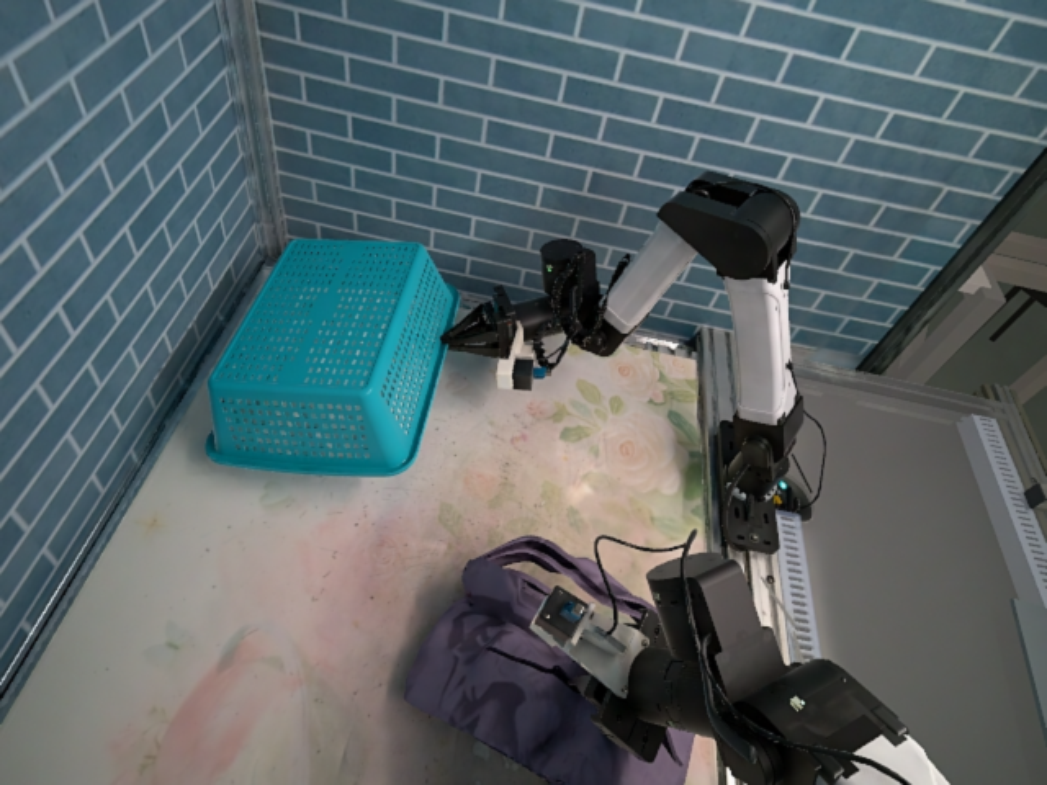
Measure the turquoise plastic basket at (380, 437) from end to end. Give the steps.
True span ~ 26.7 cm
Edges: (224, 351), (443, 362)
Apparent span = sqrt((443 - 224)**2 + (362 - 351)**2) = 219 px
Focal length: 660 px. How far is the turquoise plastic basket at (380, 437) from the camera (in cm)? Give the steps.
Distance = focal length * true span / apparent span = 660 * 26.7 / 219 = 80.5 cm
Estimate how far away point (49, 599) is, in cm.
70.8
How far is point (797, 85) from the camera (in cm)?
80.1
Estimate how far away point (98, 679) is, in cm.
65.8
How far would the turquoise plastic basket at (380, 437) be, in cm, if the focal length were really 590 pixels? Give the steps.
Distance = focal length * true span / apparent span = 590 * 26.7 / 219 = 71.9 cm
